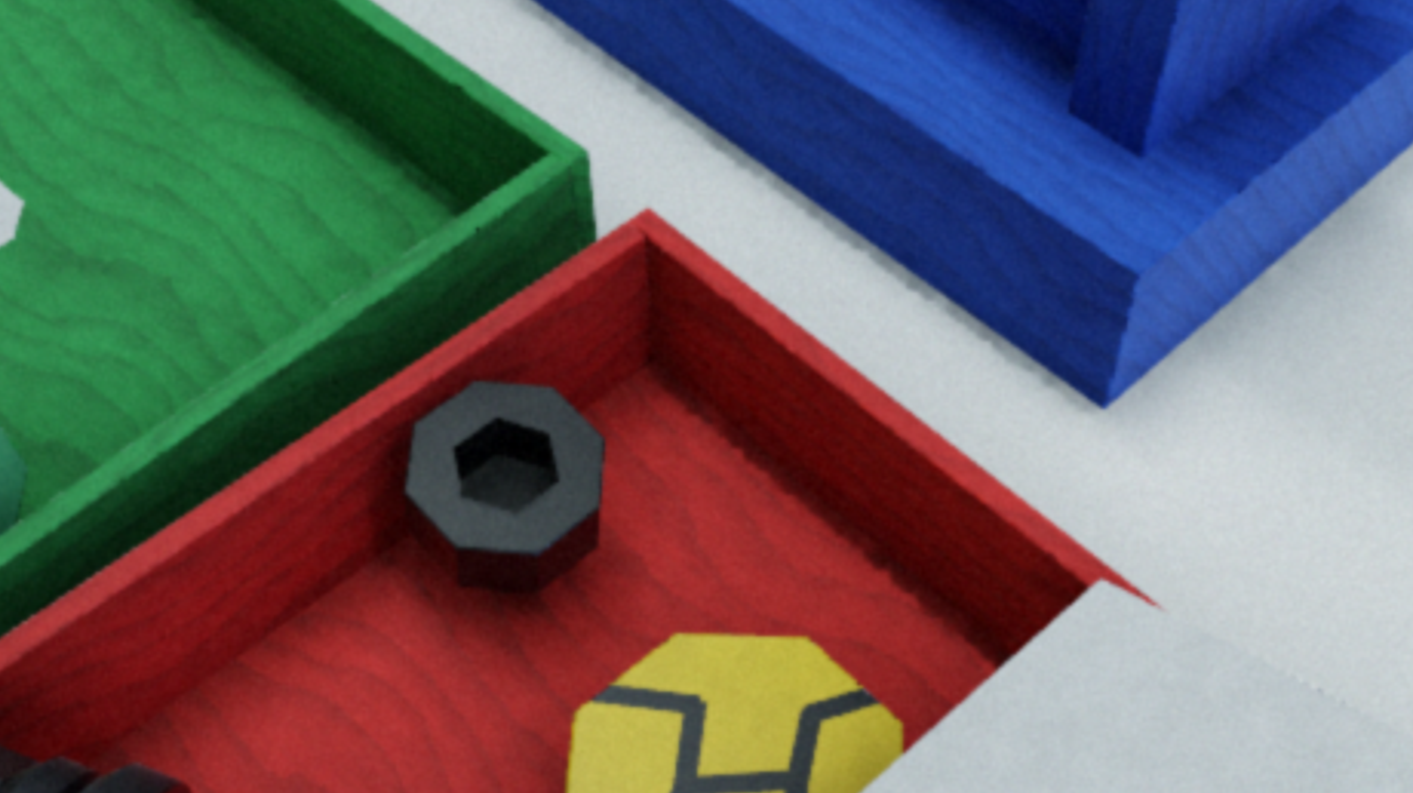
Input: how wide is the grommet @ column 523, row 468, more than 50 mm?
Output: No.
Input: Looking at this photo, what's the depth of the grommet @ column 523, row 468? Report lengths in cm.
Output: It's 24.0 cm away.
